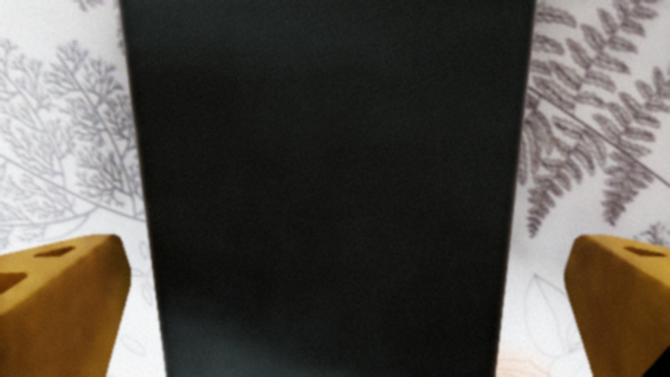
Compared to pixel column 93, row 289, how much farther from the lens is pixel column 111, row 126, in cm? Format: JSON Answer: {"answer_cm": 2.6}
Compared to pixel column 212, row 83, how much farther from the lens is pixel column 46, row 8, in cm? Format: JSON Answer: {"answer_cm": 2.9}
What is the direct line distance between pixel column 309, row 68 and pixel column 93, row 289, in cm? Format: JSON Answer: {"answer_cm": 5.7}
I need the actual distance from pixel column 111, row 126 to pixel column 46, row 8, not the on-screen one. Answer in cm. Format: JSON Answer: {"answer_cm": 2.9}
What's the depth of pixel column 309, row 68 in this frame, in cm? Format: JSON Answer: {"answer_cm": 8.2}
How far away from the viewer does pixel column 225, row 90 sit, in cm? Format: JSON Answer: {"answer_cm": 8.3}
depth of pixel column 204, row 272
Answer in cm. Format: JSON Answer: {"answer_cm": 9.4}
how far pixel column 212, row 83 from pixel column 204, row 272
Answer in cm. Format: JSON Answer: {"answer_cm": 3.5}
